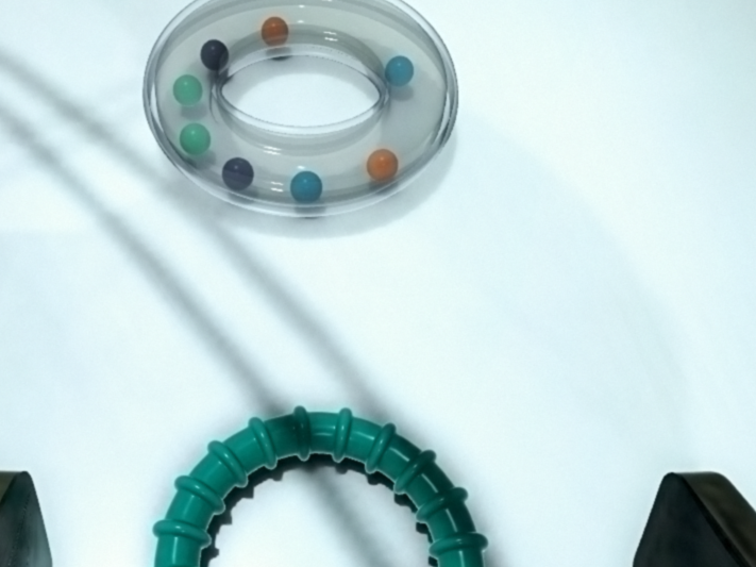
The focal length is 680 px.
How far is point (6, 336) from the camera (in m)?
0.156
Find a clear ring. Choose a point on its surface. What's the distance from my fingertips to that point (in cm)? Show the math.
Where the fingertips would meet: at (336, 459), depth ≈ 10.7 cm
Clear ring: at (413, 47), depth ≈ 17.5 cm
Forward = object depth − fingertip depth = 17.5 − 10.7 = 6.8 cm
Right of the fingertips ≈ 2.4 cm
Down from the fingertips ≈ -9.7 cm
Total distance = √(forward² + right² + down²) = √(6.8² + 2.4² + (-9.7)²) = 12.1 cm
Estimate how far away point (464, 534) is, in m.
0.123
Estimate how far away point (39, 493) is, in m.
0.138
